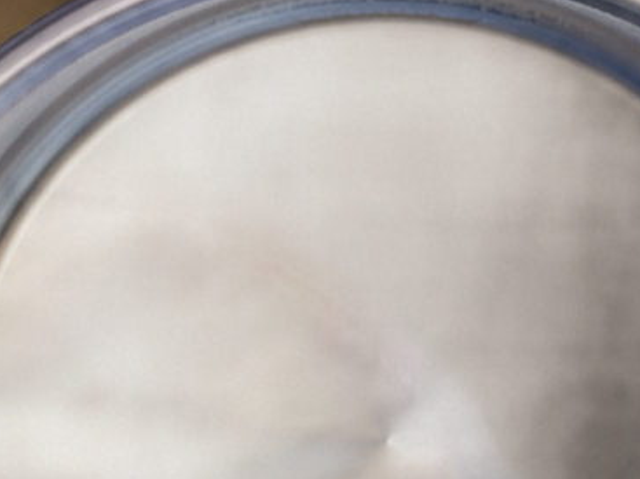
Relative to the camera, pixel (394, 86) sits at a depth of 0.17 meters.
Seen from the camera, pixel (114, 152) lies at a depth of 0.17 meters.
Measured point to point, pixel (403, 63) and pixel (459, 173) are 0.01 meters apart.
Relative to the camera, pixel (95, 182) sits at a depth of 0.17 meters.
